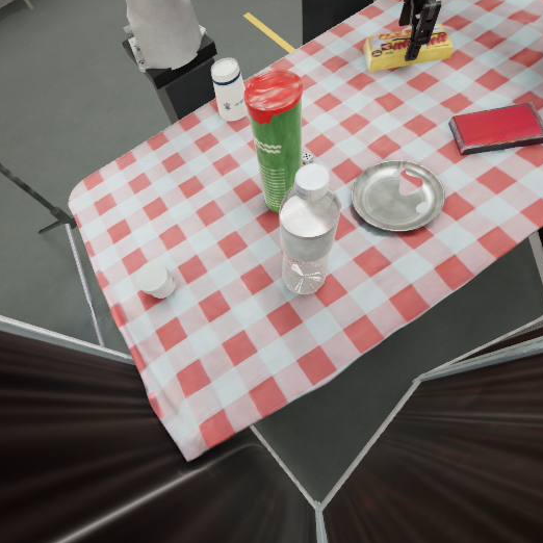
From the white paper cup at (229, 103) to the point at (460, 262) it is 50.6 cm.
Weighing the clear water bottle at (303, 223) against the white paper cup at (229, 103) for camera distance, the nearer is the clear water bottle.
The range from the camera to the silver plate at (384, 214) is 50.5 cm.
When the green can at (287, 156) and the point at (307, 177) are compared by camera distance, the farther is the green can at (287, 156).
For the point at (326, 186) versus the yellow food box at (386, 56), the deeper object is the yellow food box at (386, 56).
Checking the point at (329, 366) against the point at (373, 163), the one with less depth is the point at (329, 366).
